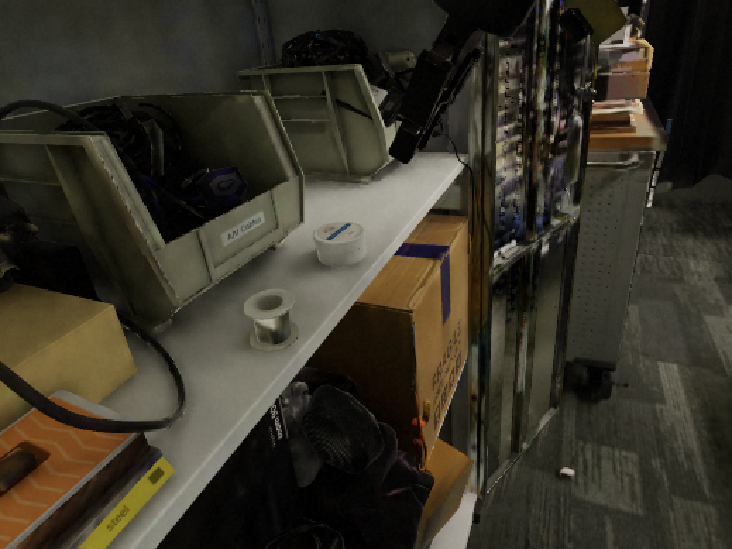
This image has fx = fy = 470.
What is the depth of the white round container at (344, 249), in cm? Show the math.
Real size: about 5.3 cm
Opposite edges: (314, 244), (364, 244)
Apparent size = 364 - 314 = 50 px
Distance = focal length * real size / apparent size = 470 * 5.3 / 50 = 49.8 cm
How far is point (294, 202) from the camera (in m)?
0.515
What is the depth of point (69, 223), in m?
0.419
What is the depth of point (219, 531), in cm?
46.0
